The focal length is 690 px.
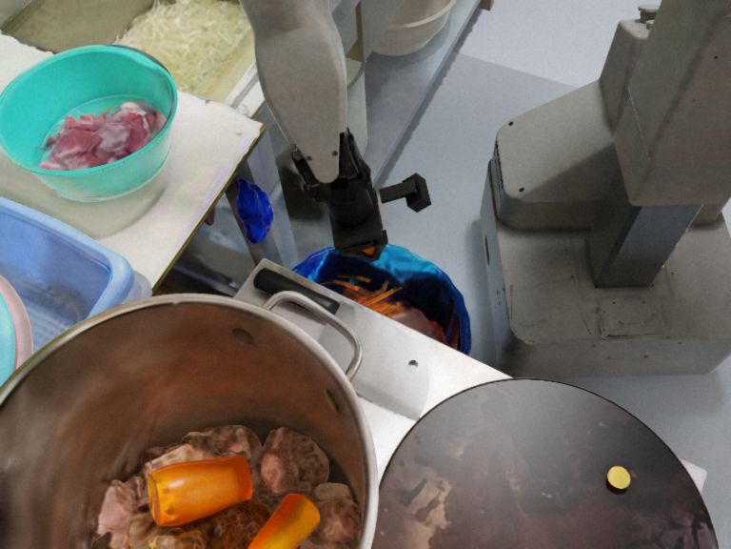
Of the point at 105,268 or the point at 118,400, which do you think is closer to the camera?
the point at 118,400

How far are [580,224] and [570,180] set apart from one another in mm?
142

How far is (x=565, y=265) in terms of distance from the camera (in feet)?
4.81

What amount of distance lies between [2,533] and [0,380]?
15.2 centimetres

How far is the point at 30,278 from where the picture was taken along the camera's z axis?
0.85m

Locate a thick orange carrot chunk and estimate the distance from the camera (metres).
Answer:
(200, 494), 0.668 metres

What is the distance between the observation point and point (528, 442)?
766mm

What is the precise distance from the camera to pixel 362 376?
0.85 meters

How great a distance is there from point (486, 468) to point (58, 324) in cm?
52.3

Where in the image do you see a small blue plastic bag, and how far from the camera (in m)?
[253, 208], 1.092 m

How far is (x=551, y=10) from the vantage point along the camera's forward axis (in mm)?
2236

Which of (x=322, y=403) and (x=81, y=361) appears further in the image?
(x=322, y=403)

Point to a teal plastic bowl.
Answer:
(134, 73)

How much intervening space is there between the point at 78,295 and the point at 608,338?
1002 mm

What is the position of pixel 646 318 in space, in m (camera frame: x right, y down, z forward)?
(0.570, 0.090, 1.396)

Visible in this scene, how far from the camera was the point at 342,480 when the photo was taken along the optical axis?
2.586 ft

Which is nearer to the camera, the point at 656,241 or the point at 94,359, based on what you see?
the point at 94,359

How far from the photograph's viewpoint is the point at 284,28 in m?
0.70

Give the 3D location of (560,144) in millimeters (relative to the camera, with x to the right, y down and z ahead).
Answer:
(398, -266, 1410)

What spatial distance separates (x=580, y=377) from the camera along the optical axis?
60.43 inches
